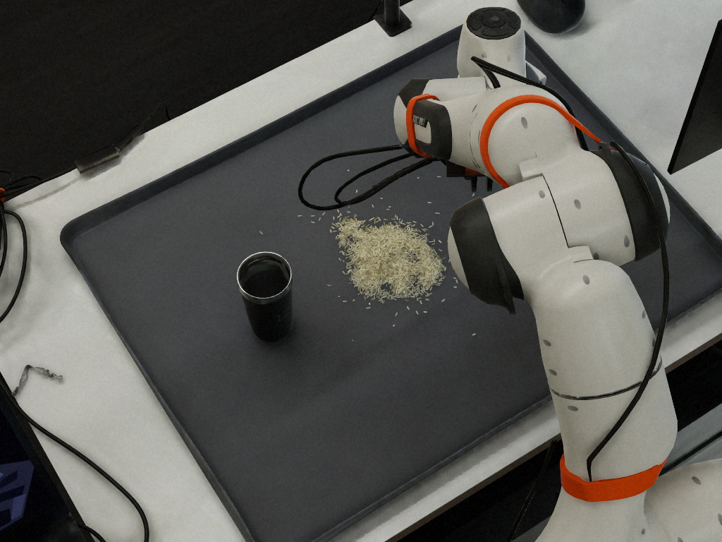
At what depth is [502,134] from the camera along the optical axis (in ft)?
4.306

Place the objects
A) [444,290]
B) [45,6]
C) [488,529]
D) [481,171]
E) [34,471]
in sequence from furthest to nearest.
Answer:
1. [45,6]
2. [488,529]
3. [444,290]
4. [34,471]
5. [481,171]

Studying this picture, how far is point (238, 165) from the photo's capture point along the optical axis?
202.5 centimetres

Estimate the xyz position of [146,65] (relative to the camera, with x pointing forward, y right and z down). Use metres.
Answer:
(3.100, -0.504, -0.483)

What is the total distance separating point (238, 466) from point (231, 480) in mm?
21

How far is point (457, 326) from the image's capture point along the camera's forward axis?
1870mm

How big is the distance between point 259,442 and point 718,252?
2.360ft

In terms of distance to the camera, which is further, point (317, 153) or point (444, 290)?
point (317, 153)

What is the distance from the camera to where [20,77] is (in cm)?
308.8

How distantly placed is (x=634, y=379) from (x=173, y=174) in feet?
3.207

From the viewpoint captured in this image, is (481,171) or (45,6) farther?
(45,6)

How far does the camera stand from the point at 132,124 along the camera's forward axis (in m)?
3.009

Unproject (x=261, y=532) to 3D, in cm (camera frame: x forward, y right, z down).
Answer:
(171.7, -13.0, 34.0)

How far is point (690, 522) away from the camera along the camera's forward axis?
128.2cm

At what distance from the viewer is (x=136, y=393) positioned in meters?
1.830

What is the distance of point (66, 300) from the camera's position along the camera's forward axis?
75.22 inches

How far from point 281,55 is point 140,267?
4.215ft
